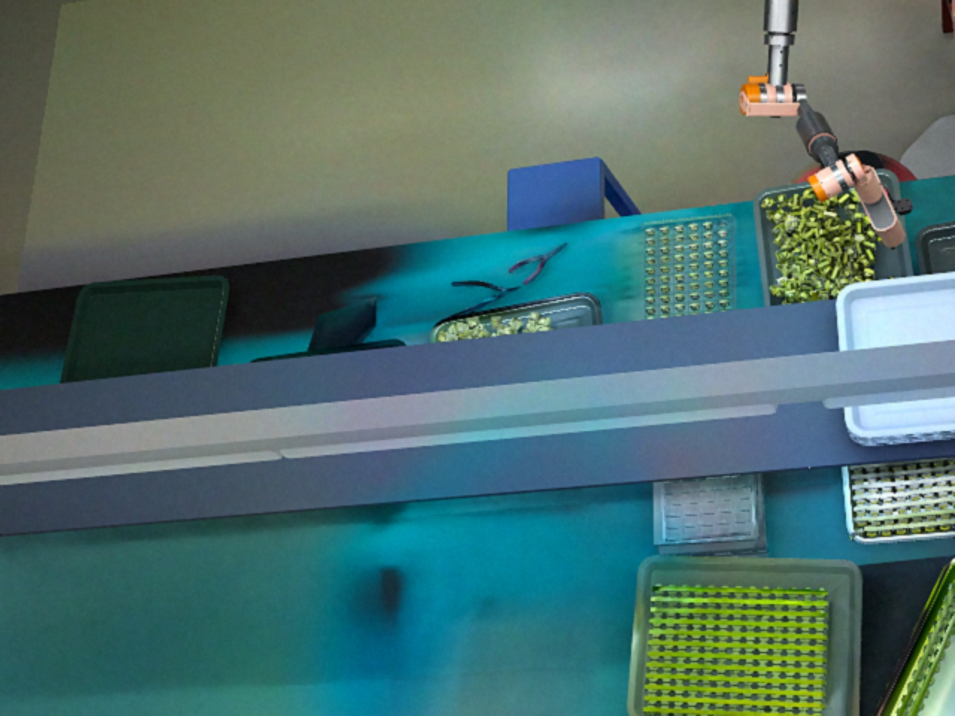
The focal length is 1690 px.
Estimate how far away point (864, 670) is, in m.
3.083
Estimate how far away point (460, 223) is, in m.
4.608
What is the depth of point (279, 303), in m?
3.787
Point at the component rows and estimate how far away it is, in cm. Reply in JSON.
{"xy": [878, 528], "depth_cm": 316.1}
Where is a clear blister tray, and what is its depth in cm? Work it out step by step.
Location: (658, 284)
Edge pixels: (640, 268), (736, 264)
Span in the image = √((736 − 640)² + (268 − 264)²) = 96 px
Real span ≈ 20.1 cm
Depth = focal length × real span / span in the image = 1690 × 20.1 / 96 = 353.8 cm
